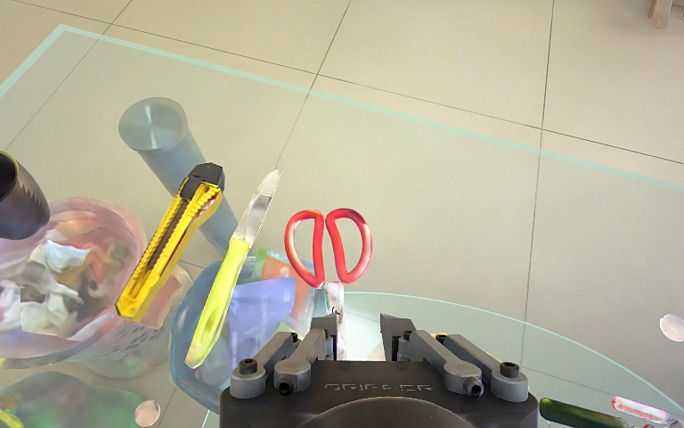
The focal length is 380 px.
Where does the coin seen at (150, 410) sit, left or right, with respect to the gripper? left
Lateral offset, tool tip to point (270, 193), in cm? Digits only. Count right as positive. -7.4
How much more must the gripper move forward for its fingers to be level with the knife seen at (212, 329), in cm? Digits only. 7.3
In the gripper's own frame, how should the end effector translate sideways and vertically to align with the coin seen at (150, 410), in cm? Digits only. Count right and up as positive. (-14.8, -8.3)
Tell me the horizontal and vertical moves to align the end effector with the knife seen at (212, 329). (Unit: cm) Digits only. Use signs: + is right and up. (-11.0, -3.0)
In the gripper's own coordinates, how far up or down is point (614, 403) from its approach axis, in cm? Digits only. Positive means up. -8.2
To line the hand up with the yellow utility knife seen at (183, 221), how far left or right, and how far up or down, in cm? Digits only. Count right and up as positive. (-14.6, +5.3)
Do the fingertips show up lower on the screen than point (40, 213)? yes
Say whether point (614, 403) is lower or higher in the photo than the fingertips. lower
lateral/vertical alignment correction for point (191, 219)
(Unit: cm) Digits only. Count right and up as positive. (-13.9, +5.4)
